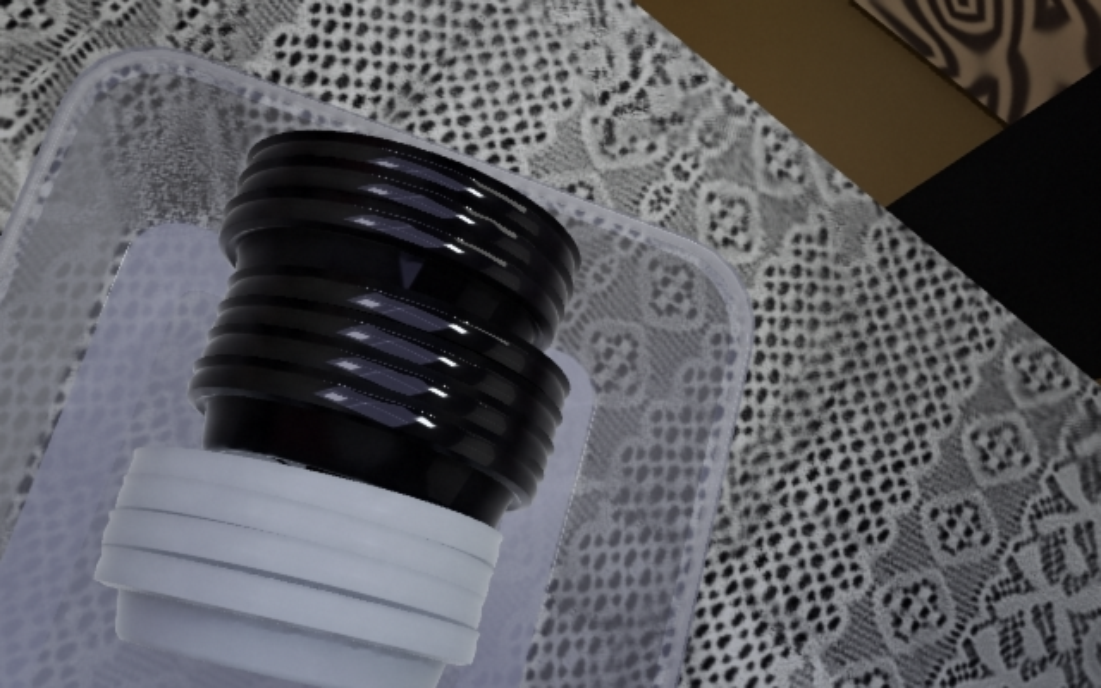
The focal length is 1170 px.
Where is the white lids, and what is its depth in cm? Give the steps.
Location: (418, 585)
Edges: (105, 530), (480, 617)
Size in pixels = √((480 − 105)² + (617 − 530)²) = 385 px
Physical size ≈ 7.7 cm
Distance from the camera = focal length × physical size / size in pixels = 1170 × 7.7 / 385 = 23.4 cm
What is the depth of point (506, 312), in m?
0.257
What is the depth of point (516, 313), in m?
0.260
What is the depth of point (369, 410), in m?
0.229
